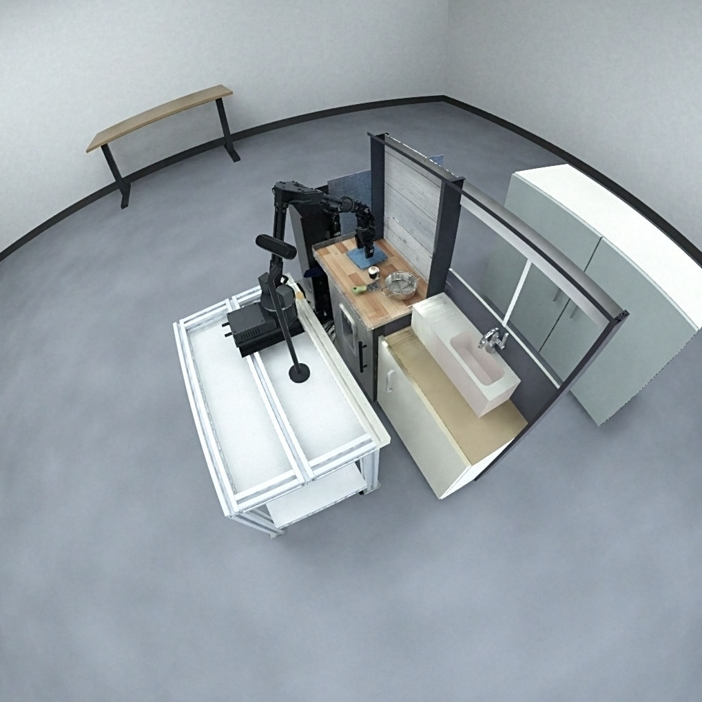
Along the camera's viewing axis, pixel (x=205, y=287) is 1840 mm out.
In this photo, of the silver metal pot at (x=398, y=289) and pixel (x=166, y=461), the one closer to the camera is the silver metal pot at (x=398, y=289).
The z-distance from the camera to the white cabinet at (x=434, y=455) is 980 mm.
